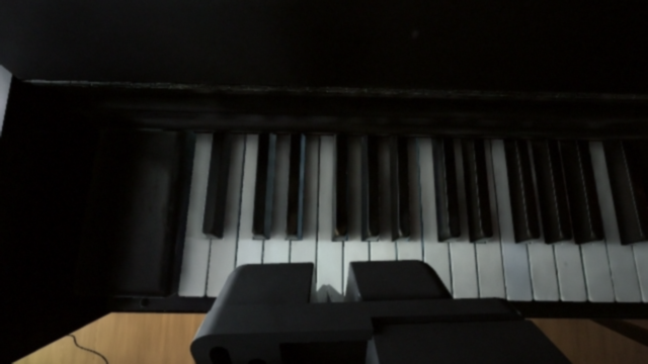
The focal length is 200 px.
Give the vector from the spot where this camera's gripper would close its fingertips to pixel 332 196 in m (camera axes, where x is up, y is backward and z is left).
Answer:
(0.066, -0.037, -0.007)

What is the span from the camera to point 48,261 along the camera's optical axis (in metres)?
0.147

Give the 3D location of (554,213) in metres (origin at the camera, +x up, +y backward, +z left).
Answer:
(-0.028, -0.176, -0.201)

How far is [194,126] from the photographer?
0.568 ft

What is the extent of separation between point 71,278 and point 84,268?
1.0 cm

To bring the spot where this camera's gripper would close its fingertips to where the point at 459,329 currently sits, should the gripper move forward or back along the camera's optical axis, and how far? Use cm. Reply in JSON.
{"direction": "back", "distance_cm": 11.3}

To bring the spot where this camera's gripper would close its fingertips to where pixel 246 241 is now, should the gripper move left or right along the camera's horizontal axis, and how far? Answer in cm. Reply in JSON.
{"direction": "left", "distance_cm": 7.0}

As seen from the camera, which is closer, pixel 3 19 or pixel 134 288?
pixel 3 19

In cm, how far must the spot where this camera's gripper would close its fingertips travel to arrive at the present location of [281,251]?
5.2

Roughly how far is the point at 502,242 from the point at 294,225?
7.35 inches

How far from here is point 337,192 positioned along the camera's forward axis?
0.573ft

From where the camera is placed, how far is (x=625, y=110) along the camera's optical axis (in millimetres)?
159

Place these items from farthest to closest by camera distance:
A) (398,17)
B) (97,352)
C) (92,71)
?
1. (97,352)
2. (92,71)
3. (398,17)

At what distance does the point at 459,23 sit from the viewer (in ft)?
0.338

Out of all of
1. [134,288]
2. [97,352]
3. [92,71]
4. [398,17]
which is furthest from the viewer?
[97,352]

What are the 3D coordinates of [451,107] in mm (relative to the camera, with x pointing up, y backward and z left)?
(58, -158, -99)

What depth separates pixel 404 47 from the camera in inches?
4.41

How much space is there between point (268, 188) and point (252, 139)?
5.1cm

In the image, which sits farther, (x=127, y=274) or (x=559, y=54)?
(x=127, y=274)

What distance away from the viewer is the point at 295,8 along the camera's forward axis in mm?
99

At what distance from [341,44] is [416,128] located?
0.099 m

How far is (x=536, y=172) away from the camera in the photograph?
19.2cm

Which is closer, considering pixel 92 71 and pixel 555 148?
pixel 92 71

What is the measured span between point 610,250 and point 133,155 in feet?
1.417

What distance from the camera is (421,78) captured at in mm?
126

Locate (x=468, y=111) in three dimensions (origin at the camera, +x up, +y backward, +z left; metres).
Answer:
(0.055, -0.158, -0.113)

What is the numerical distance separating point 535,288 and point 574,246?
0.054 metres
